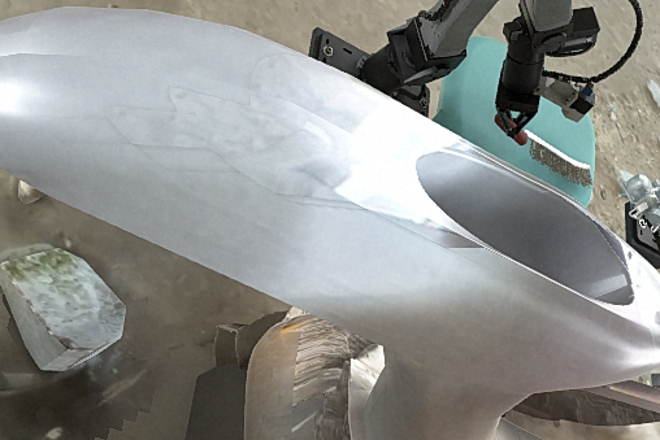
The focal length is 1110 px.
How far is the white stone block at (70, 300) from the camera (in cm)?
152.2
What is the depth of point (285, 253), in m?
0.963
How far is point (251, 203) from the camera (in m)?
0.919
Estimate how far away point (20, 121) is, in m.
0.873
